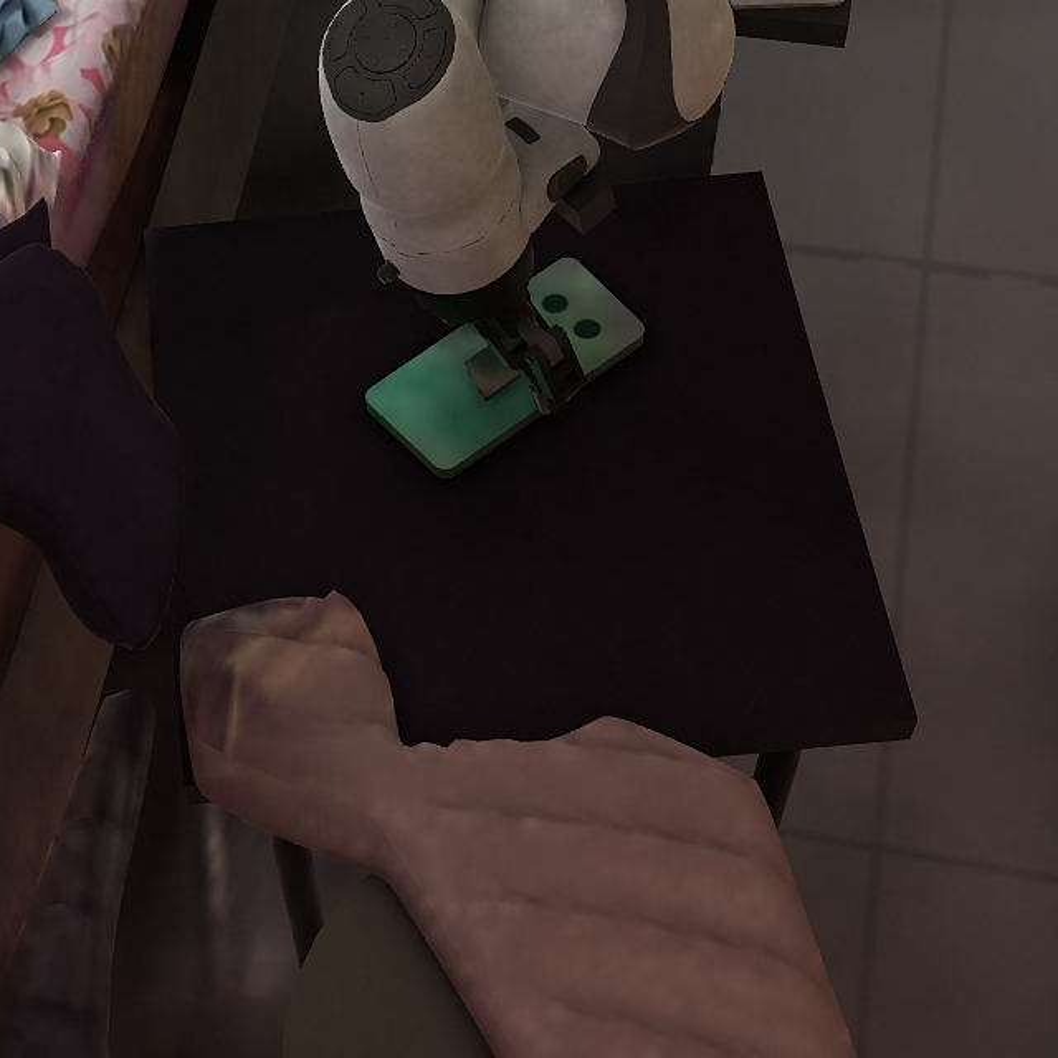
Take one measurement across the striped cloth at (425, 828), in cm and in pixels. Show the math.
True size ≈ 38.6 cm
Opposite edges: (185, 723), (841, 1010)
Size in pixels = √((841 - 185)² + (1010 - 723)²) = 716 px
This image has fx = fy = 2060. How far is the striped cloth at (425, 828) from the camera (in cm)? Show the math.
Depth = focal length × true size / size in pixels = 2060 × 38.6 / 716 = 111.1 cm
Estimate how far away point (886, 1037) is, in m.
1.542
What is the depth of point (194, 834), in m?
1.662
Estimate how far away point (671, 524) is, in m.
1.254
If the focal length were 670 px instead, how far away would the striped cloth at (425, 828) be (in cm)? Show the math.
Depth = focal length × true size / size in pixels = 670 × 38.6 / 716 = 36.1 cm
